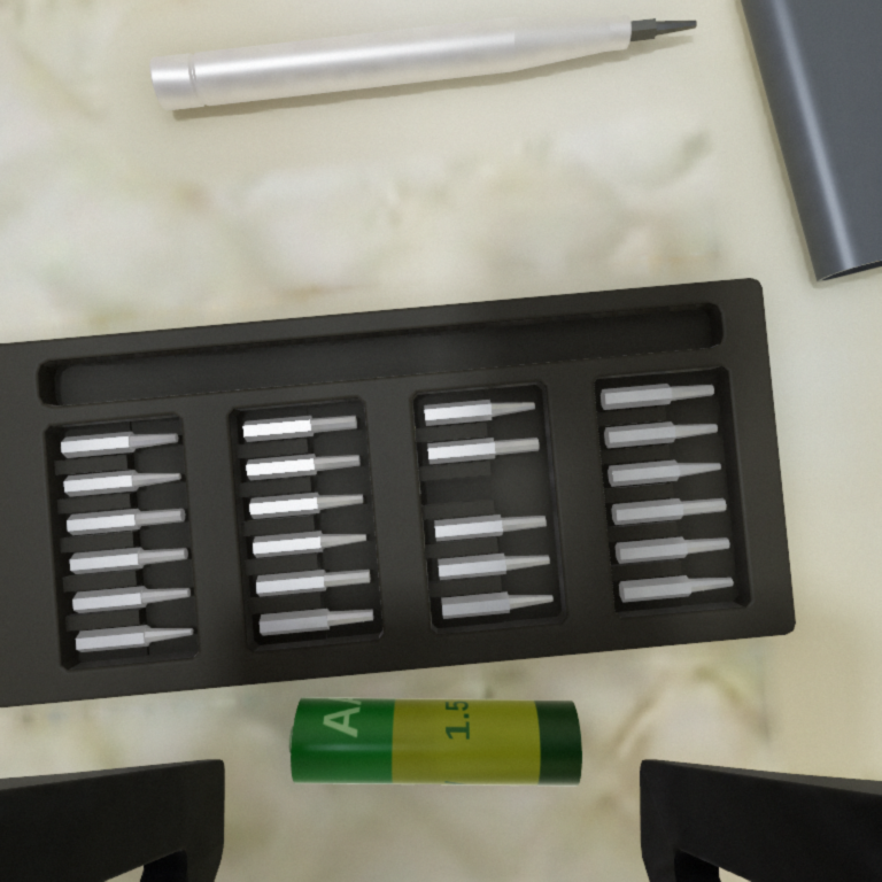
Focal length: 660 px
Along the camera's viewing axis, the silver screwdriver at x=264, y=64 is 0.119m out.
